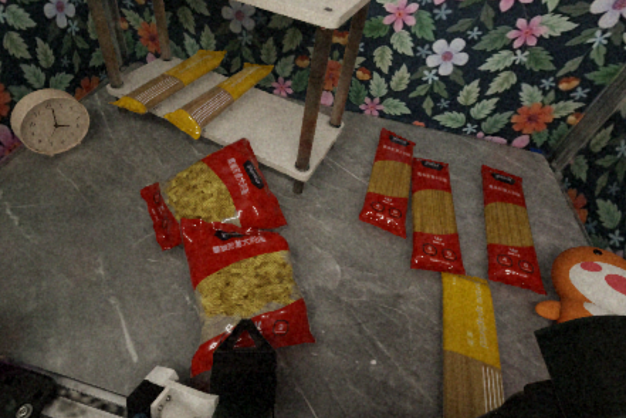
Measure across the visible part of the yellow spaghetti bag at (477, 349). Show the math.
Real size ≈ 7.9 cm
Edge pixels: (443, 350), (498, 349)
Size in the image = sqrt((498 - 443)^2 + (350 - 349)^2) = 55 px
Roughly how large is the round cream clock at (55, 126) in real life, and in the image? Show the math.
Real size ≈ 12.7 cm
Edge pixels: (25, 96), (75, 146)
Size in the image = sqrt((75 - 25)^2 + (146 - 96)^2) = 71 px
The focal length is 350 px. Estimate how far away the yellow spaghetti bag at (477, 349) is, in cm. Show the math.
Depth = focal length * real size / size in the image = 350 * 7.9 / 55 = 50.3 cm
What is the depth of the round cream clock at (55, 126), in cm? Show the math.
Depth = focal length * real size / size in the image = 350 * 12.7 / 71 = 62.6 cm
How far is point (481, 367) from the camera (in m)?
0.47
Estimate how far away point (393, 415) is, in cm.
43.3
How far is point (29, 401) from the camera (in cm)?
38.3
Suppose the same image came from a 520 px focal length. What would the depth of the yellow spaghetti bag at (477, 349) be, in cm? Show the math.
Depth = focal length * real size / size in the image = 520 * 7.9 / 55 = 74.7 cm
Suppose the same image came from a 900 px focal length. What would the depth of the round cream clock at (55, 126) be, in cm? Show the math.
Depth = focal length * real size / size in the image = 900 * 12.7 / 71 = 161.0 cm
